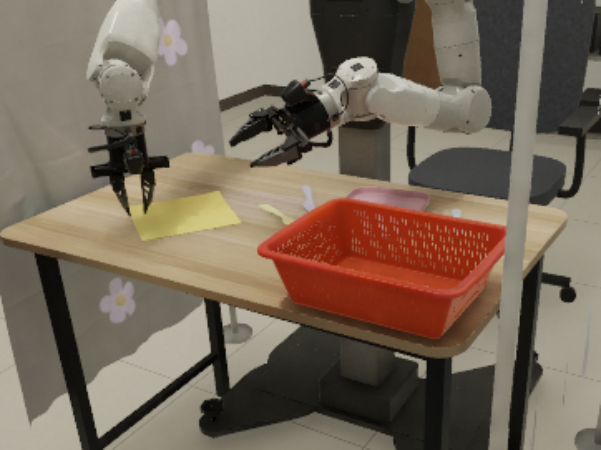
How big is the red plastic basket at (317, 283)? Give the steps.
Physical size ~ 35.2 cm
Edges: (259, 245), (484, 284)
Size in pixels = sqrt((484 - 259)**2 + (284 - 245)**2) = 228 px
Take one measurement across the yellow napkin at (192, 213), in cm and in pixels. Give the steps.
Physical size ~ 20.0 cm
Edges: (134, 224), (230, 207)
Size in pixels = sqrt((230 - 134)**2 + (224 - 207)**2) = 97 px
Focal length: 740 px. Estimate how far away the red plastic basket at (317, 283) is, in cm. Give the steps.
Distance = focal length * physical size / size in pixels = 740 * 35.2 / 228 = 114.2 cm
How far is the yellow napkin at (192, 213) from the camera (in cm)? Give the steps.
Distance = focal length * physical size / size in pixels = 740 * 20.0 / 97 = 152.6 cm
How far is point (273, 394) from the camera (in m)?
2.13
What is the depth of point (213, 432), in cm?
198.9
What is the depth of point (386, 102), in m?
1.37
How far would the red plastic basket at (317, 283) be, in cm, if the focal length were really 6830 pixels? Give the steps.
Distance = focal length * physical size / size in pixels = 6830 * 35.2 / 228 = 1054.5 cm
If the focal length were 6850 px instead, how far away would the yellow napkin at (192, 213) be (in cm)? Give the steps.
Distance = focal length * physical size / size in pixels = 6850 * 20.0 / 97 = 1412.4 cm
